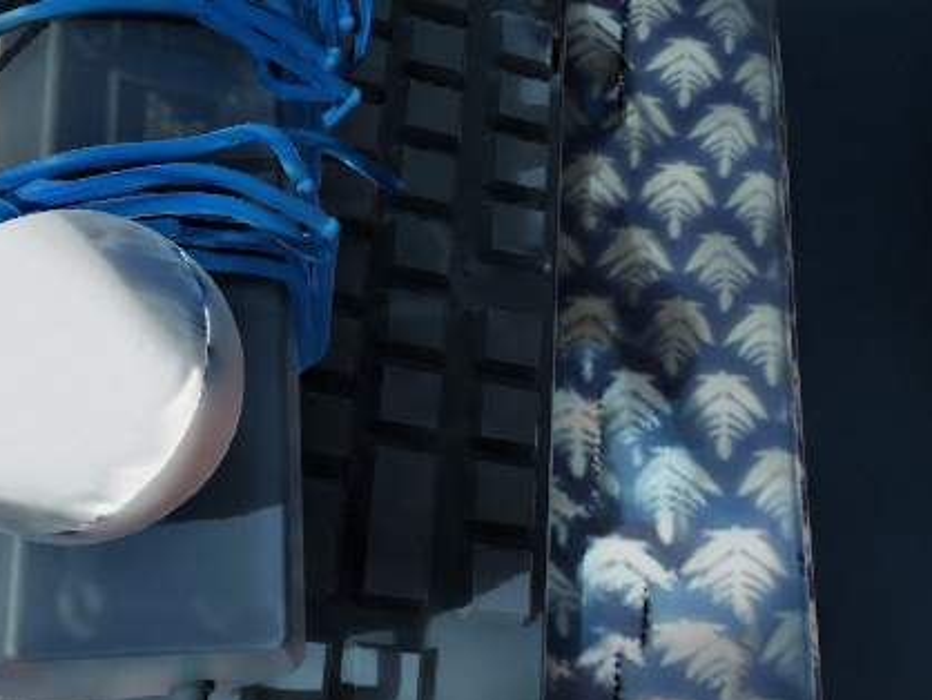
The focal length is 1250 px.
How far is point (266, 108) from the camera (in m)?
0.236
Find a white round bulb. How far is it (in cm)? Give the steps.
Pixel: (56, 395)
Edge pixels: (76, 209), (76, 543)
Span in the image = 543 − 209 = 334 px
Real span ≈ 4.4 cm
Distance from the camera = focal length × real span / span in the image = 1250 × 4.4 / 334 = 16.5 cm
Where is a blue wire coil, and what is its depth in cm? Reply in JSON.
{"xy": [317, 81], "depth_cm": 24.2}
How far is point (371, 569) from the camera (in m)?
0.274
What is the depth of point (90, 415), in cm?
15.5
